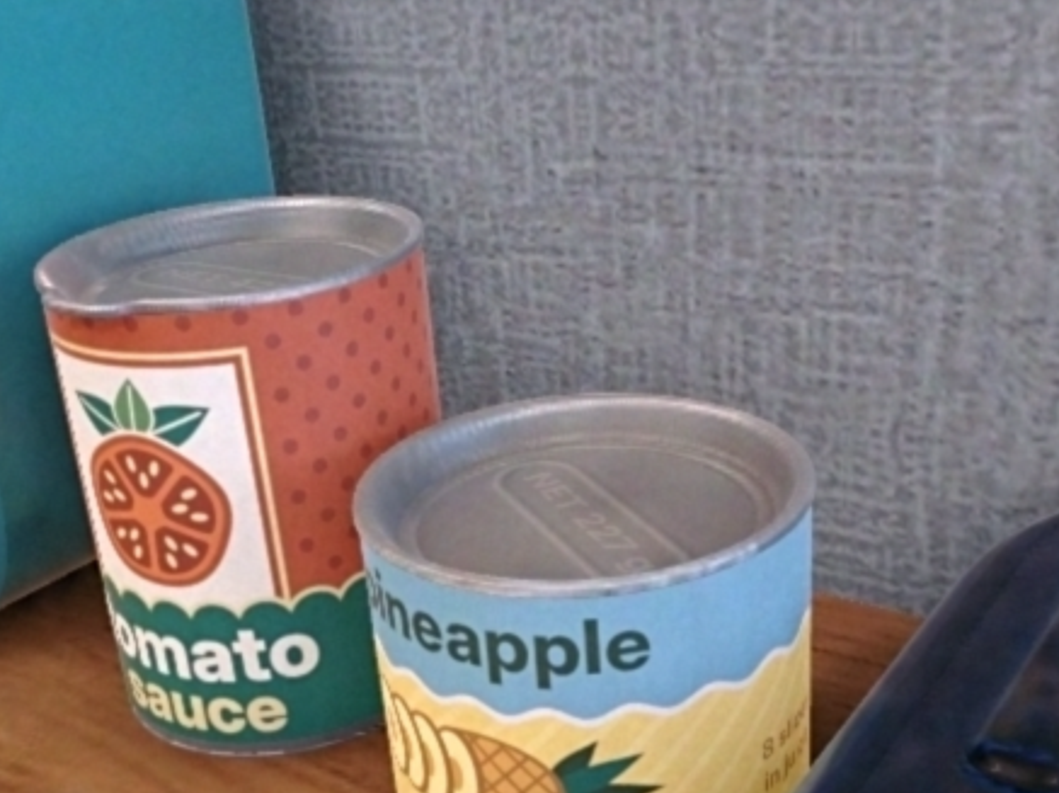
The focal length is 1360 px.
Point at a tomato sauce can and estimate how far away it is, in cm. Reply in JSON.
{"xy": [287, 406], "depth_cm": 21.2}
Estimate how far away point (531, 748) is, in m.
0.182
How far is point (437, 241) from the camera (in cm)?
30.6
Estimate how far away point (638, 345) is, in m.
0.286
